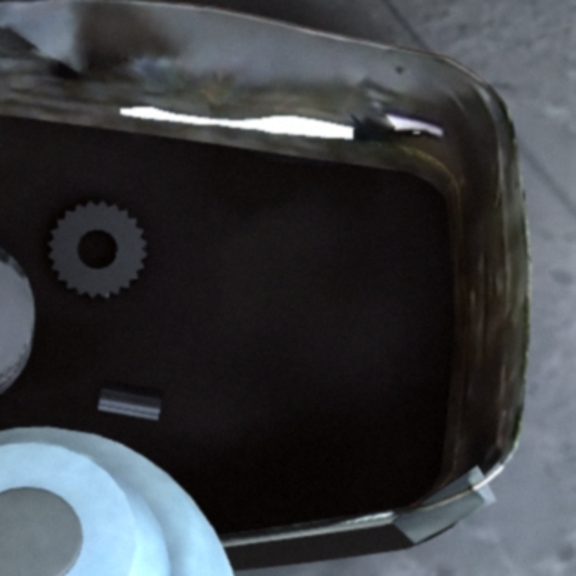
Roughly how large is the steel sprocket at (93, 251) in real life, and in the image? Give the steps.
Actual size ≈ 3.7 cm
Endpoints: (50, 251), (144, 251)
Size in the image = 144 − 50 = 94 px
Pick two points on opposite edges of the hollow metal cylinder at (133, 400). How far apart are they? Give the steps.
Actual size ≈ 2.5 cm
Endpoints: (99, 394), (161, 405)
Size in the image = √((161 − 99)² + (405 − 394)²) = 63 px
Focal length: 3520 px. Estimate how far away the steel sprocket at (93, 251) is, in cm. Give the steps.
Depth = focal length × actual size / size in the image = 3520 × 3.7 / 94 = 138.6 cm
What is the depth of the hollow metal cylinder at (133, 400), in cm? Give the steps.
Depth = focal length × actual size / size in the image = 3520 × 2.5 / 63 = 139.7 cm
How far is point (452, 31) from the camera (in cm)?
142.8
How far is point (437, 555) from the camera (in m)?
1.389
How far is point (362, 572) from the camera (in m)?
1.388
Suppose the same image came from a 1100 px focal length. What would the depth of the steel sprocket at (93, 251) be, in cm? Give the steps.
Depth = focal length × actual size / size in the image = 1100 × 3.7 / 94 = 43.3 cm
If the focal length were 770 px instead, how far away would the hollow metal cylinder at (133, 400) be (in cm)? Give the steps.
Depth = focal length × actual size / size in the image = 770 × 2.5 / 63 = 30.6 cm
